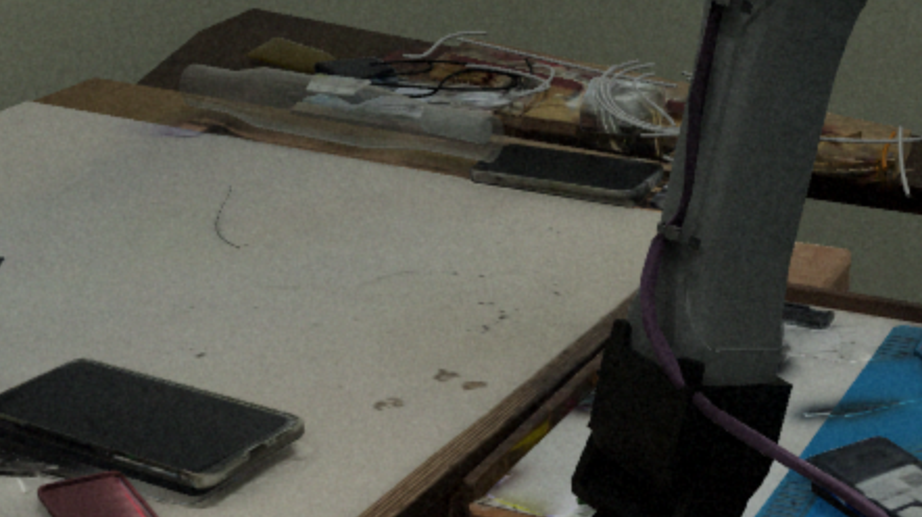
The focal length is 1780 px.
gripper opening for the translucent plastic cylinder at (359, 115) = 0.2 feet
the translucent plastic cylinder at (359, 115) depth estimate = 5.1 feet
